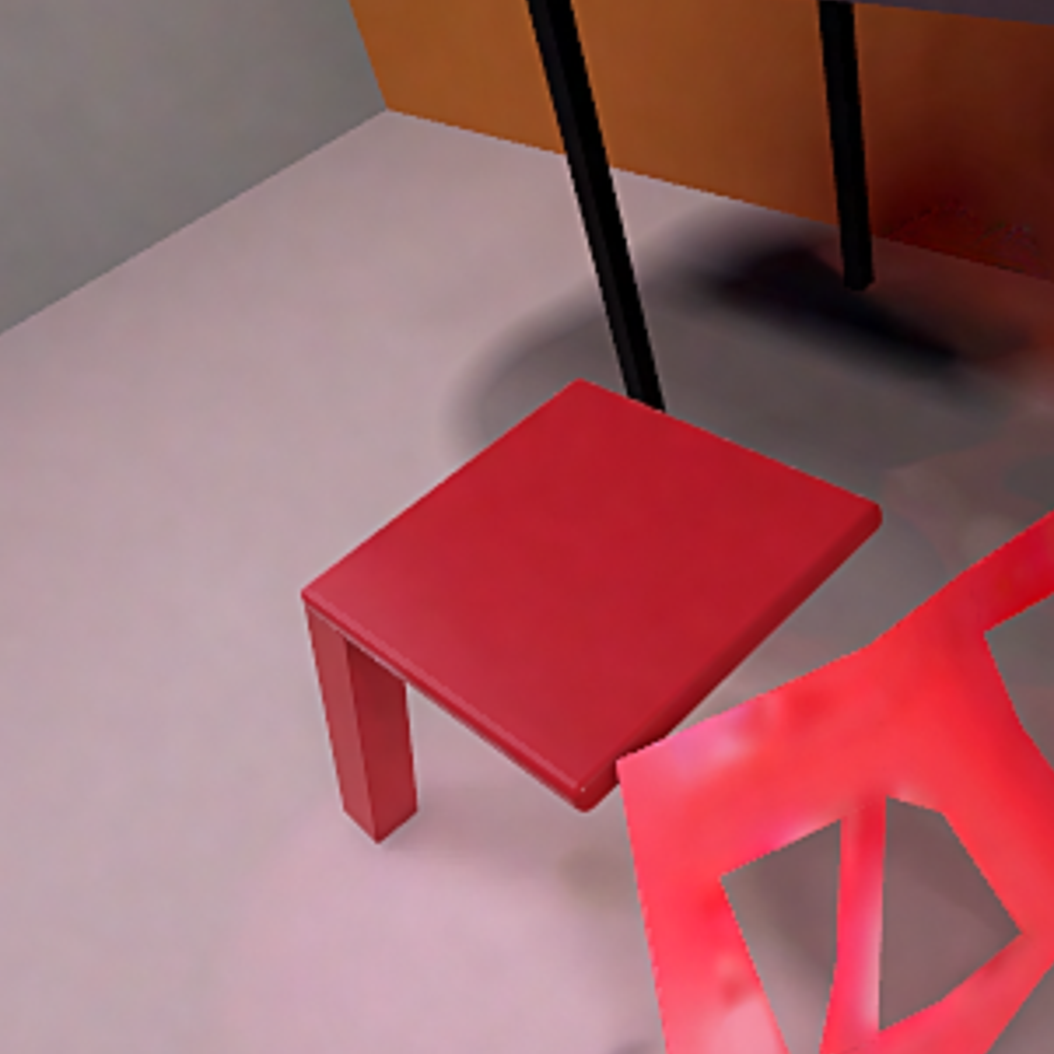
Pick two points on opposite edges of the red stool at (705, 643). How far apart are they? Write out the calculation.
Actual size ≈ 51.9 cm
Endpoints: (527, 417), (1005, 1025)
Size in pixels = √((1005 − 527)² + (1025 − 417)²) = 773 px
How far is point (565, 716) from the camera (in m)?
0.674
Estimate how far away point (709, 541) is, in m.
0.750
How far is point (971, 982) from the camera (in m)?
0.776
